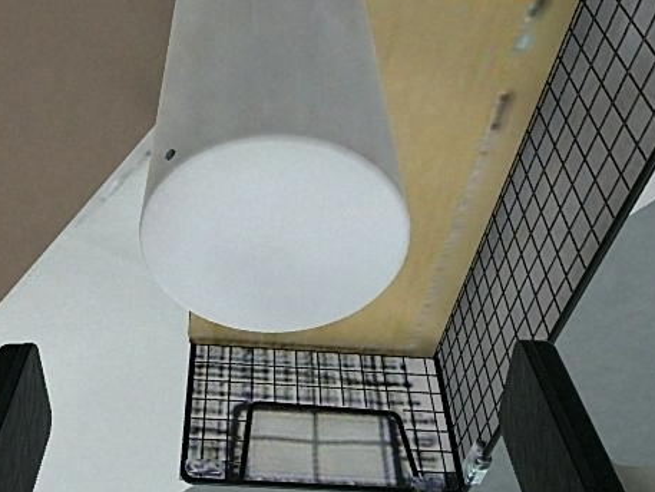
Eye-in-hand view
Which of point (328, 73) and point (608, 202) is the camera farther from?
Point (608, 202)

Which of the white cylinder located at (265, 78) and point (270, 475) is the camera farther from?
Point (270, 475)

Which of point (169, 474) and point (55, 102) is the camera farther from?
Point (169, 474)

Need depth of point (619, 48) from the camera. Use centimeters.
32.0 cm

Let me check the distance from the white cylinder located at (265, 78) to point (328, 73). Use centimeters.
1.6 cm

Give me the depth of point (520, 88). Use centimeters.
36.3 cm

